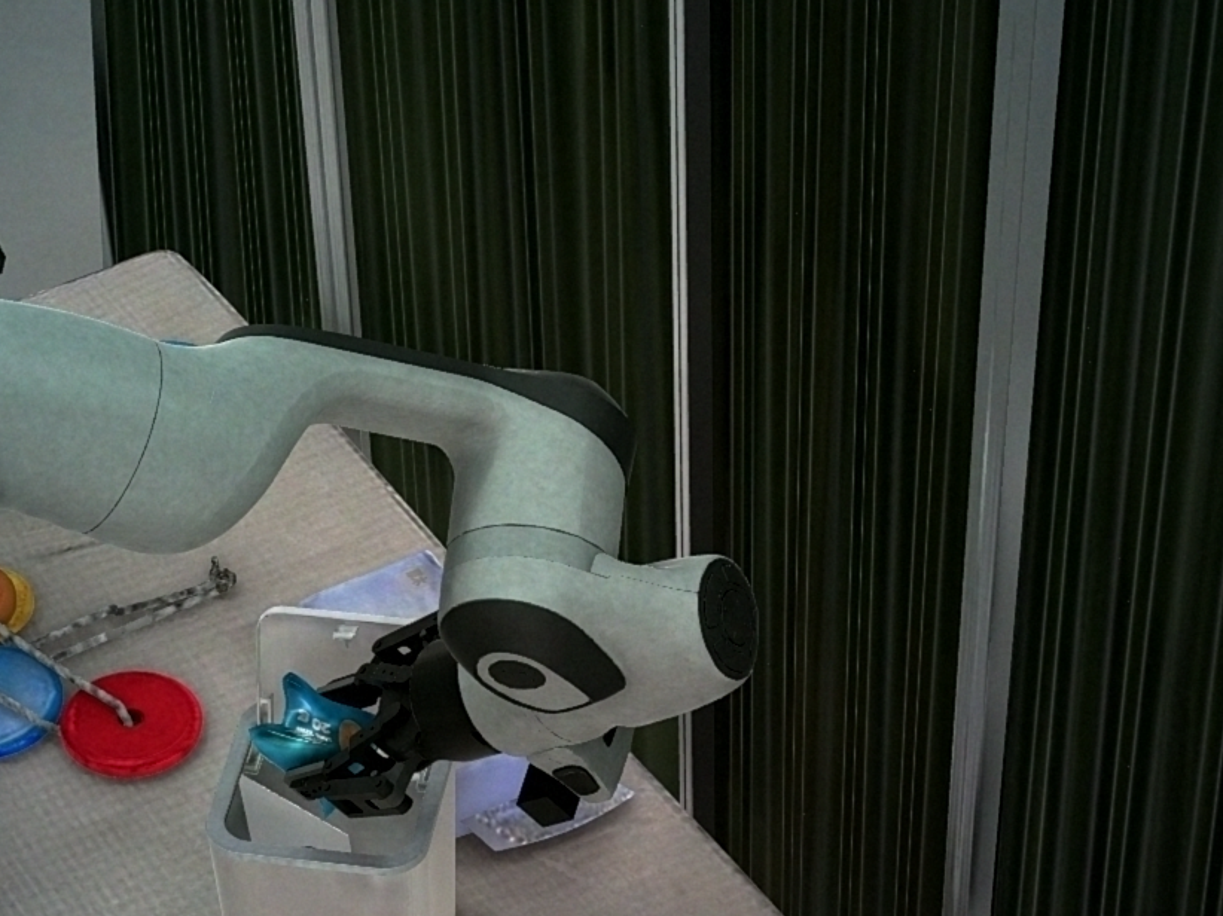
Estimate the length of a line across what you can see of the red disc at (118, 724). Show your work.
Actual size ≈ 9.9 cm
Opposite edges: (59, 724), (201, 724)
Size in pixels = 201 − 59 = 142 px
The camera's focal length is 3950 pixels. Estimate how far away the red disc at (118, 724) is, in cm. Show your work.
Distance = focal length × actual size ÷ size in pixels = 3950 × 9.9 ÷ 142 = 275.4 cm
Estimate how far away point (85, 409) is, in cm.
201.8
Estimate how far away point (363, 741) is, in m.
2.346
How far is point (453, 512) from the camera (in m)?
2.199
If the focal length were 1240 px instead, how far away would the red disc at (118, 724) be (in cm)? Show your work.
Distance = focal length × actual size ÷ size in pixels = 1240 × 9.9 ÷ 142 = 86.5 cm
